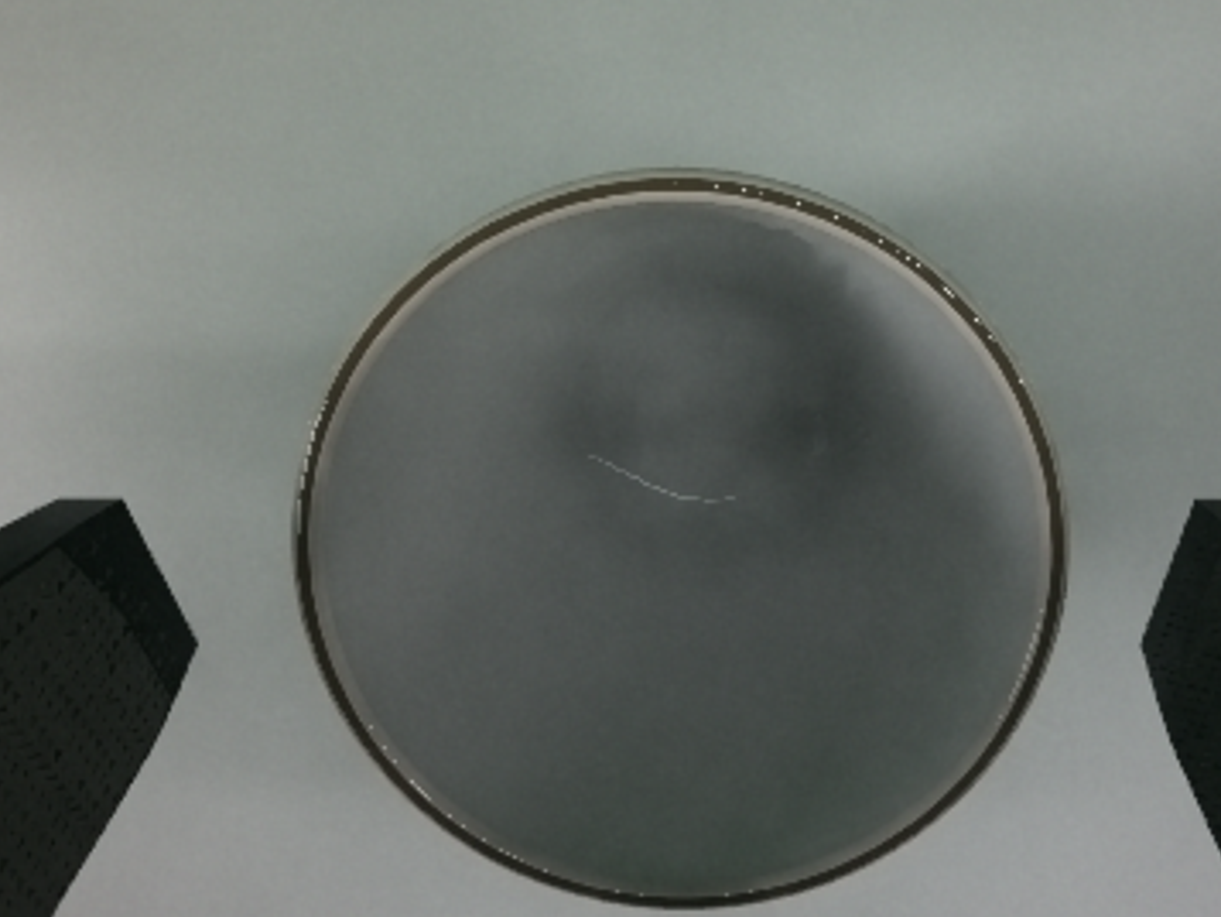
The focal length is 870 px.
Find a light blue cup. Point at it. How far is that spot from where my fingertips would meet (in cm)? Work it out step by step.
Where the fingertips would meet: pixel (663, 567), depth ≈ 8.5 cm
Light blue cup: pixel (576, 508), depth ≈ 14.2 cm
Forward = object depth - fingertip depth = 14.2 - 8.5 = 5.7 cm
Right of the fingertips ≈ -2.0 cm
Down from the fingertips ≈ 0.2 cm
Distance = √(forward² + right² + down²) = √(5.7² + (-2.0)² + 0.2²) = 6.0 cm
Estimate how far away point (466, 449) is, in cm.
11.7
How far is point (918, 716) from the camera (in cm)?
9.7
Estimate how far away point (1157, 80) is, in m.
0.145
